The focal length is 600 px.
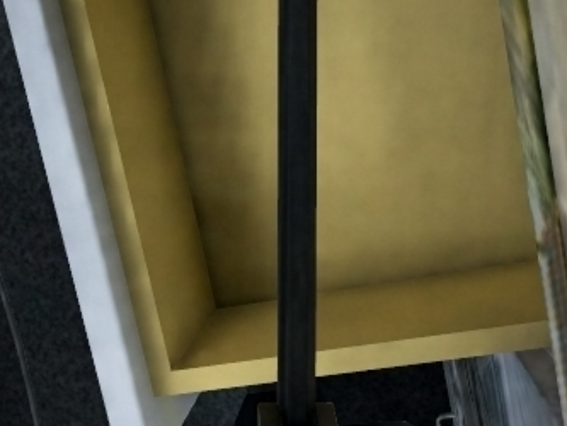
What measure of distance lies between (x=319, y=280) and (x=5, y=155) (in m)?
0.974

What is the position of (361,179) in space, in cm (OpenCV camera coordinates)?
(5.0, -2.1, 38.1)

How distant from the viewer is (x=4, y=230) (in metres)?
1.193

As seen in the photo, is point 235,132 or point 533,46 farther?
point 235,132

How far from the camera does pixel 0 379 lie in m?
1.250

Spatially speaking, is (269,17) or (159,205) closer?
(159,205)

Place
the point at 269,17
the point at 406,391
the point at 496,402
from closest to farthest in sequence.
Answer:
the point at 269,17 < the point at 496,402 < the point at 406,391

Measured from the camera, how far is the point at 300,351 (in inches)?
6.96

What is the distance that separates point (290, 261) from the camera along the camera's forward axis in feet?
0.575

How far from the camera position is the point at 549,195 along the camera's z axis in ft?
0.705

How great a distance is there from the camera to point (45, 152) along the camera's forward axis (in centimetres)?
28.2

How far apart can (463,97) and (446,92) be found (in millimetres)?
11

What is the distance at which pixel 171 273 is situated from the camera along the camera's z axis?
338 mm

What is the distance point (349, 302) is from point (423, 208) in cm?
7.6

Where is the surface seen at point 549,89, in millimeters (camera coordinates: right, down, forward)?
(89, -41, 202)

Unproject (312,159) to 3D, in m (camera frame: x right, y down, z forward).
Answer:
(0.009, -0.016, 0.176)

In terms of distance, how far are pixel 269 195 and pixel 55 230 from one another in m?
0.907

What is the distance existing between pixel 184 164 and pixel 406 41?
161mm

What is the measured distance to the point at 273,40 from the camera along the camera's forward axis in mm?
373

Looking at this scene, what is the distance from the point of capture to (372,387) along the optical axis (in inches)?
45.11

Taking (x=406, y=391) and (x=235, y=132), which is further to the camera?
(x=406, y=391)

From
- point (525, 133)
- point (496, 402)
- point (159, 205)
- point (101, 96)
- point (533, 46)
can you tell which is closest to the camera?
point (533, 46)

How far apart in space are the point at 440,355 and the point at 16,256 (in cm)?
109.8
